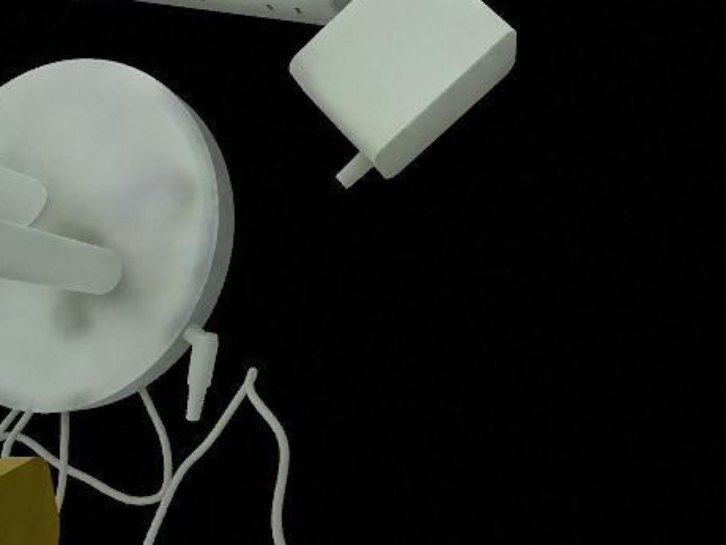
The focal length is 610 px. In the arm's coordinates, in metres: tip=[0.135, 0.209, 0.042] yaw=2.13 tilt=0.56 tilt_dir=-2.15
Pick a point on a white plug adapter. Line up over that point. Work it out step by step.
White plug adapter: pixel (410, 59)
Where the gripper would land: (471, 408)
Gap right in the picture ~ -0.015 m
Gap up in the picture ~ 0.121 m
Picture right, in the arm's axes = (cos(yaw), sin(yaw)) = (cos(2.13), sin(2.13)) = (-0.531, 0.848)
Picture up, in the arm's axes = (-sin(yaw), cos(yaw)) = (-0.848, -0.531)
Move = gap right * picture right + gap up * picture up = -0.015 * (-0.531, 0.848) + 0.121 * (-0.848, -0.531) = (-0.095, -0.077) m
Target = tip + move = (0.135, 0.209) + (-0.095, -0.077) = (0.040, 0.132) m
Distance to move = sqrt((-0.095)**2 + (-0.077)**2) = 0.122 m
Lined up before moving (within 0.02 m)? 0.122 >= 0.02, so no
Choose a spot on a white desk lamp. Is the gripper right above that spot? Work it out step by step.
White desk lamp: pixel (70, 251)
Where the gripper would land: (471, 408)
Gap right in the picture ~ -0.135 m
Gap up in the picture ~ 0.055 m
Picture right, in the arm's axes = (cos(yaw), sin(yaw)) = (cos(2.13), sin(2.13)) = (-0.531, 0.848)
Picture up, in the arm's axes = (-sin(yaw), cos(yaw)) = (-0.848, -0.531)
Move = gap right * picture right + gap up * picture up = -0.135 * (-0.531, 0.848) + 0.055 * (-0.848, -0.531) = (0.025, -0.144) m
Target = tip + move = (0.135, 0.209) + (0.025, -0.144) = (0.160, 0.065) m
Distance to move = sqrt(0.025**2 + (-0.144)**2) = 0.146 m
Lined up (within 0.02 m)? 0.146 >= 0.02, so no
